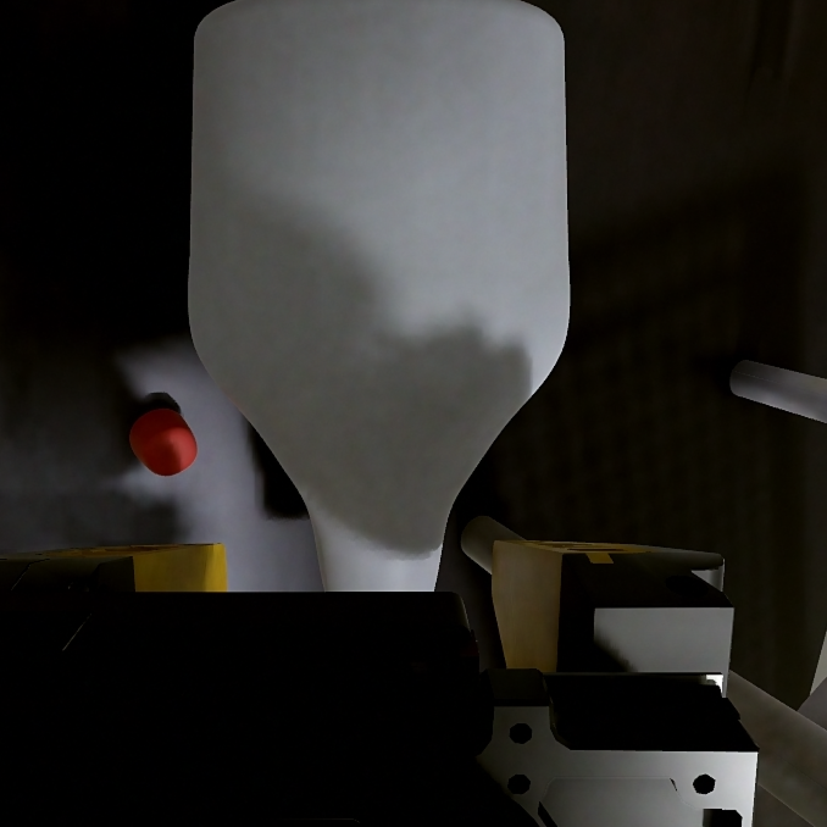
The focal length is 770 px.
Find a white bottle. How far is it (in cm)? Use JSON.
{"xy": [354, 273], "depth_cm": 14.5}
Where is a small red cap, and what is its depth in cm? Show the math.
Pixel: (166, 456)
Edges: (144, 414), (182, 470)
Apparent size = √((182 - 144)² + (470 - 414)²) = 68 px
Actual size ≈ 1.9 cm
Distance from the camera = focal length × actual size / apparent size = 770 × 1.9 / 68 = 21.5 cm
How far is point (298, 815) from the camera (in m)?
0.07
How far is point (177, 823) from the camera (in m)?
0.06
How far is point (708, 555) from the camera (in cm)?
12.4
